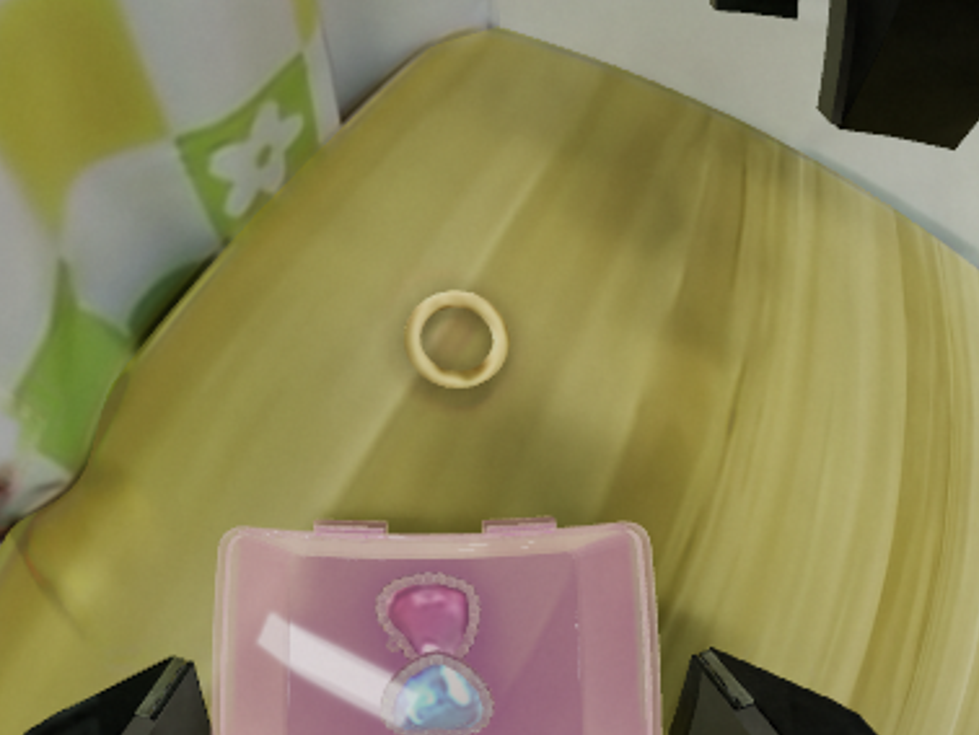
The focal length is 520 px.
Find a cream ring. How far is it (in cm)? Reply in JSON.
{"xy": [436, 371], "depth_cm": 18.2}
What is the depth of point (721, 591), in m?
0.142
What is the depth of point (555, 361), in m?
0.191
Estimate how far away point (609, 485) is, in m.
0.165
